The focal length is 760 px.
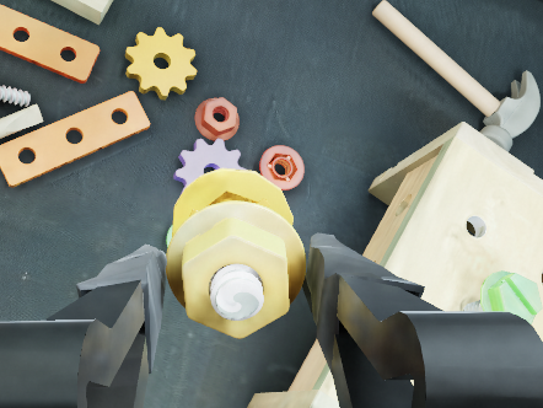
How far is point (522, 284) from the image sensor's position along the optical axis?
16.28 inches

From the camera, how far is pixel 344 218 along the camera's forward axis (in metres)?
0.59

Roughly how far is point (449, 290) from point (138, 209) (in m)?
0.22

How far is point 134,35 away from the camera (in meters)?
0.57

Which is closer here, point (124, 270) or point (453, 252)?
point (124, 270)

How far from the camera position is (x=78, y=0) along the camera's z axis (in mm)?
541

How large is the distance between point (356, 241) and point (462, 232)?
129mm

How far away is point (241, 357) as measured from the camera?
535mm

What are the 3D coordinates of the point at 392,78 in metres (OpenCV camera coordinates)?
(0.098, -0.103, 0.629)

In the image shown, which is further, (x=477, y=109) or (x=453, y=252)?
(x=477, y=109)

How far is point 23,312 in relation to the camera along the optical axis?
1.633 feet

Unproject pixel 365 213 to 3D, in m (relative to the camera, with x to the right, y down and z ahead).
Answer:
(0.072, 0.007, 0.592)

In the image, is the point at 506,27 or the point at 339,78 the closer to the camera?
the point at 339,78

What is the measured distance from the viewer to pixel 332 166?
0.59m

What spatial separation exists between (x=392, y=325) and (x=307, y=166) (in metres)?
0.46

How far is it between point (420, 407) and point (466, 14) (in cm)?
60.2

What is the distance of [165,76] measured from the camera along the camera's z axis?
0.56 meters

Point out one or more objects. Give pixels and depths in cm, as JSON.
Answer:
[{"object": "yellow gear", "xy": [175, 48], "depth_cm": 56.7}, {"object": "orange strip", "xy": [46, 41], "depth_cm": 54.1}, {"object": "red nut", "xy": [291, 182], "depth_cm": 56.5}, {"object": "yellow nut", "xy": [243, 225], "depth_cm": 17.7}]
